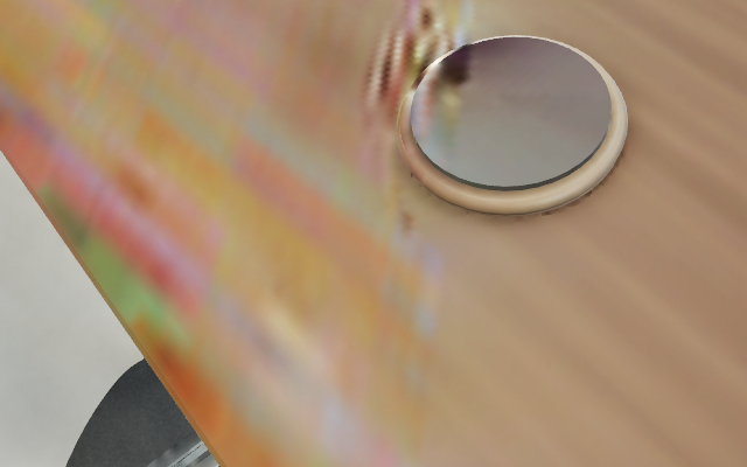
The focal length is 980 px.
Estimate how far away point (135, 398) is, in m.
1.012
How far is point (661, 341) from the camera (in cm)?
17.3
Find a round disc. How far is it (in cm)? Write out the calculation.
Pixel: (501, 160)
Edges: (396, 126), (627, 126)
Size in the image = 627 − 396 = 231 px
Actual size ≈ 4.7 cm
Depth = focal length × actual size ÷ size in the image = 980 × 4.7 ÷ 231 = 19.9 cm
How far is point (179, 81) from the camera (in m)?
0.229
